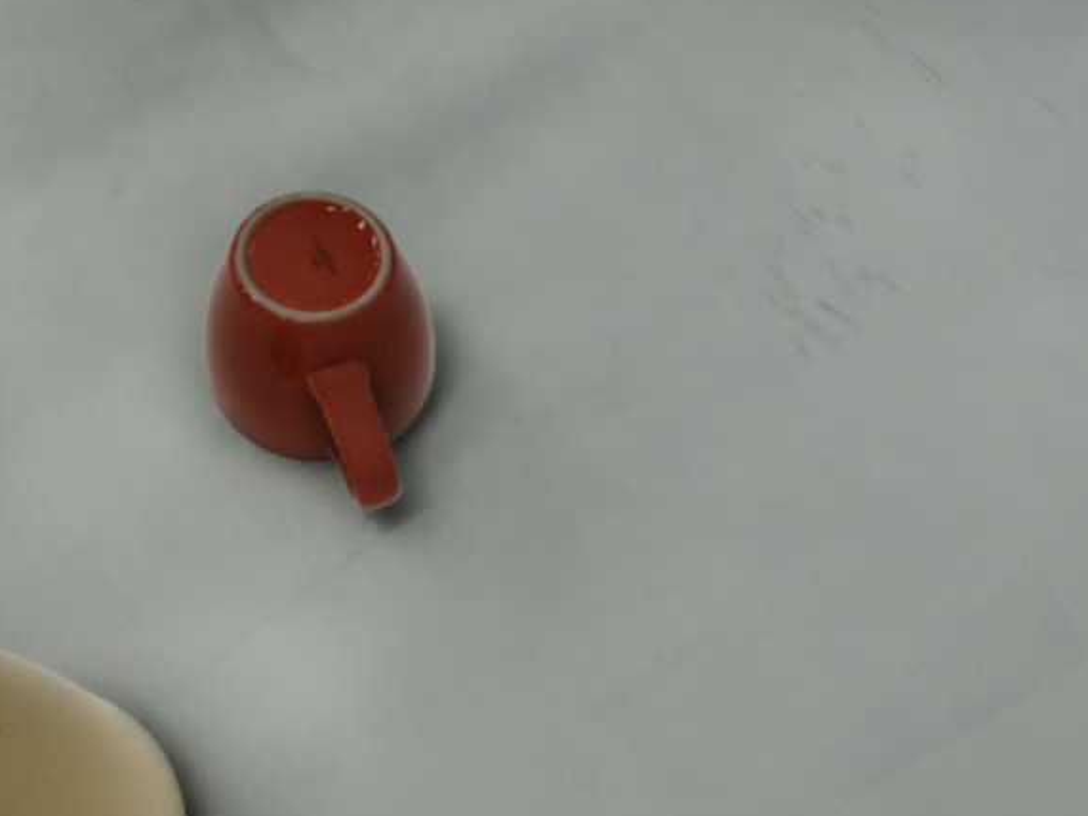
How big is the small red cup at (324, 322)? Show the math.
Actual size ≈ 7.2 cm
Opposite edges: (286, 457), (358, 204)
Apparent size = √((358 - 286)² + (457 - 204)²) = 263 px
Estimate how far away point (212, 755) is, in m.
0.227
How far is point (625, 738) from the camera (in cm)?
24.2
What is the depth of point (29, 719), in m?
0.152
